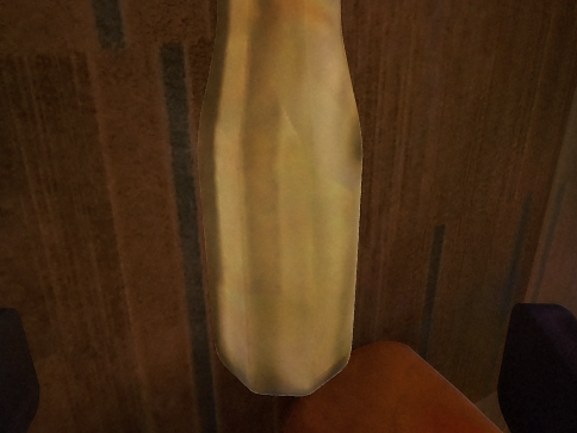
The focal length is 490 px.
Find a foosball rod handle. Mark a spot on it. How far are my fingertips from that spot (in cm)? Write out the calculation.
Where the fingertips would meet: at (267, 313), depth ~ 8.8 cm
Foosball rod handle: at (277, 271), depth ~ 9.8 cm
Ahead = object depth - fingertip depth = 9.8 - 8.8 = 1.0 cm
Right of the fingertips ~ 0.2 cm
Down from the fingertips ~ -0.5 cm
Total distance = sqrt(ahead**2 + right**2 + down**2) = sqrt(1.0**2 + 0.2**2 + (-0.5)**2) = 1.1 cm
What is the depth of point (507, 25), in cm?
131.6
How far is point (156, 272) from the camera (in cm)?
104.5
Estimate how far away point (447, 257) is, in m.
1.55
